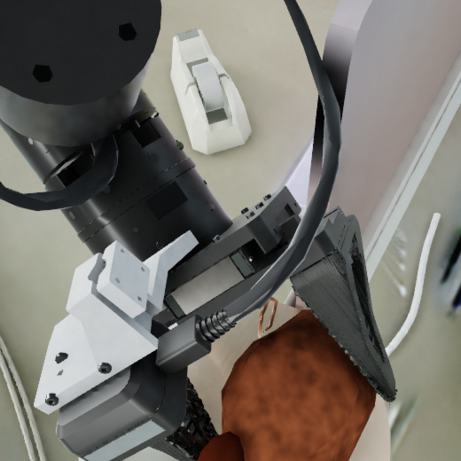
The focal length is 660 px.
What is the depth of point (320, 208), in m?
0.210
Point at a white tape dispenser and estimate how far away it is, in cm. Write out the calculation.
Pixel: (231, 116)
Edge pixels: (188, 30), (225, 149)
Size in the image = sqrt((225 - 188)^2 + (149 - 30)^2) = 125 px
Physical size ≈ 12.7 cm
Depth = focal length * physical size / size in the image = 660 * 12.7 / 125 = 67.1 cm
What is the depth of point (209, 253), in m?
0.250
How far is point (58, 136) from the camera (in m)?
0.221
